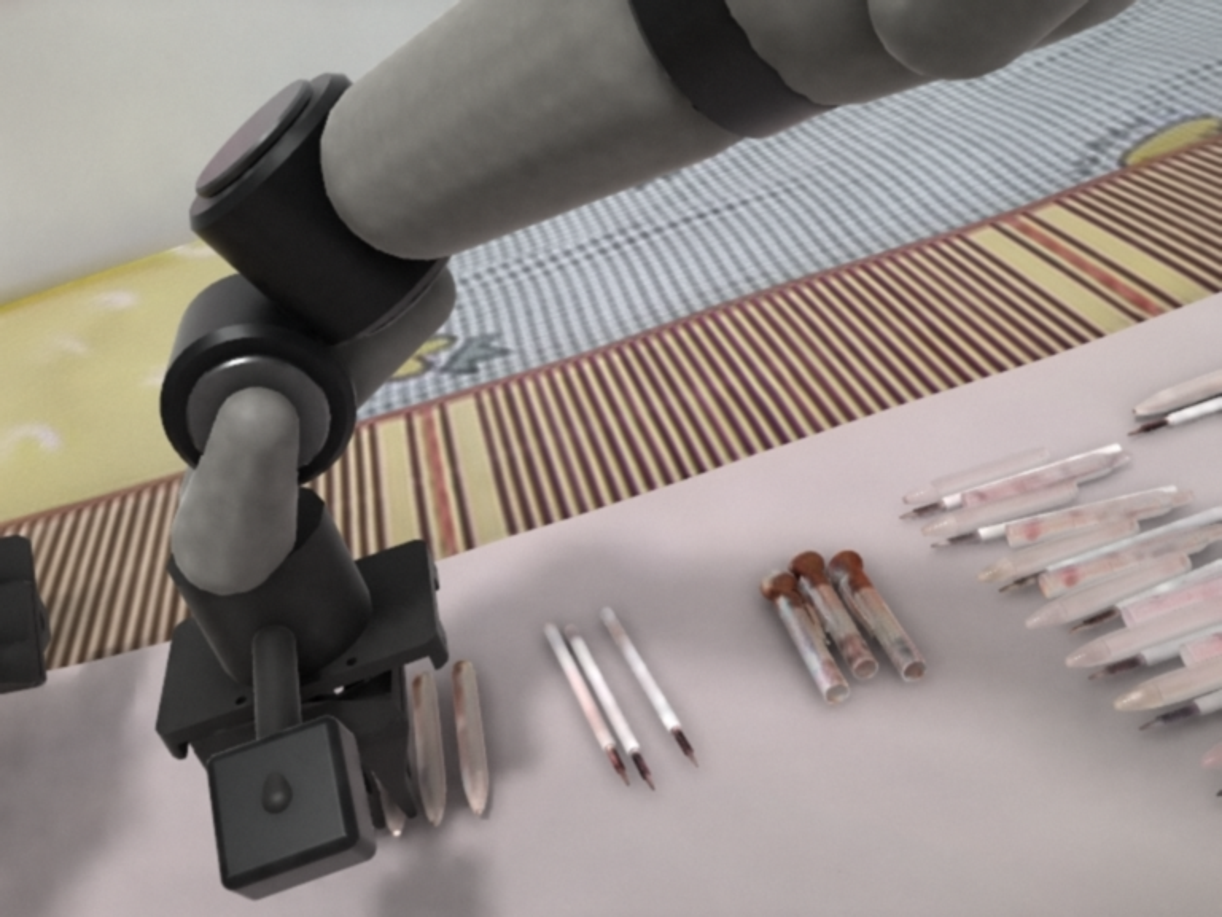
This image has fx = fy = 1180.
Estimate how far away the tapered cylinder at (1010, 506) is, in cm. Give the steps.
Physical span: about 7.3 cm
Endpoints: (921, 532), (1077, 487)
Apparent span = sqrt((1077 - 921)^2 + (532 - 487)^2) = 162 px
Distance = focal length * physical span / apparent span = 1180 * 7.3 / 162 = 53.2 cm
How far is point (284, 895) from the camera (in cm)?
46.9
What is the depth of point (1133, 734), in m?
0.433
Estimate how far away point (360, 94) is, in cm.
30.4
